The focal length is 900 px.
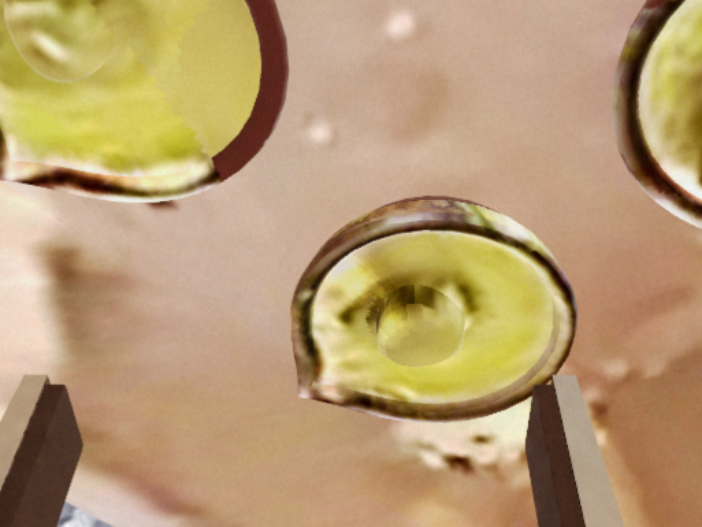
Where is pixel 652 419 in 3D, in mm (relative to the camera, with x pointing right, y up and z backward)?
(90, -47, -265)

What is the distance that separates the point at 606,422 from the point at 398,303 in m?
0.102

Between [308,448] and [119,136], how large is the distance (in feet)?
0.384

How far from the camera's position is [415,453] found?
0.291 metres

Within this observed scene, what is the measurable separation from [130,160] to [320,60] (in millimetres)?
49

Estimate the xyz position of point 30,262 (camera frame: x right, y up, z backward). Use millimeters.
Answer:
(-82, 0, -232)

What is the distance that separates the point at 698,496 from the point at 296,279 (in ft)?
0.417

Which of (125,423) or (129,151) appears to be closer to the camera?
(129,151)

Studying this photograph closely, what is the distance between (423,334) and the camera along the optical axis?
0.208 metres

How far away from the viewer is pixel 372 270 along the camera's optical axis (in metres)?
0.212

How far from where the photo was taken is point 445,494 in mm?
295

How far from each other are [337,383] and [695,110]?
11.3cm

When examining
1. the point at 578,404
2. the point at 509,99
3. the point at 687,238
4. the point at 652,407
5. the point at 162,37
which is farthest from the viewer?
the point at 652,407

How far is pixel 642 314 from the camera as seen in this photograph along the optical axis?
247 mm

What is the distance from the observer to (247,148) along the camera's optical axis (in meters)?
0.190

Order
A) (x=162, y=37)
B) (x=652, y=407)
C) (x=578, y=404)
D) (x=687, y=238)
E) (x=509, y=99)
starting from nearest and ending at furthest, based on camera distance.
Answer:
(x=578, y=404), (x=162, y=37), (x=509, y=99), (x=687, y=238), (x=652, y=407)

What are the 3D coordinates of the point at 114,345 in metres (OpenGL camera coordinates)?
(-0.063, -0.022, -0.239)

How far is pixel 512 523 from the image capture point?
0.942 ft

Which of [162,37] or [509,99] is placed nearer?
[162,37]

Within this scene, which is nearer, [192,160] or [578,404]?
[578,404]

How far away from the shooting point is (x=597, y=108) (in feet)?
0.684

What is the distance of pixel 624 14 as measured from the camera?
19.4cm
